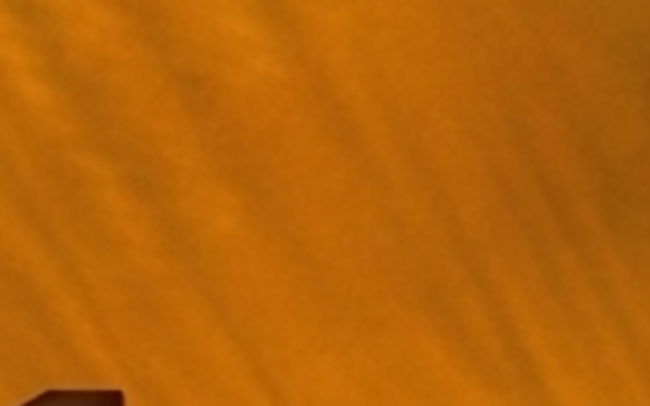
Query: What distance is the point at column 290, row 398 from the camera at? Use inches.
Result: roughly 6.6in
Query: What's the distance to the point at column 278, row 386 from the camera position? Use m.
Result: roughly 0.167m
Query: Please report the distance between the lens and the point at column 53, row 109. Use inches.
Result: roughly 6.1in
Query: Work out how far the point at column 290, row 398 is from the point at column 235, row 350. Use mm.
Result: roughly 8mm
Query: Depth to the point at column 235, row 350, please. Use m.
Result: roughly 0.166m
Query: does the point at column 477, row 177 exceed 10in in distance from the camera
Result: no
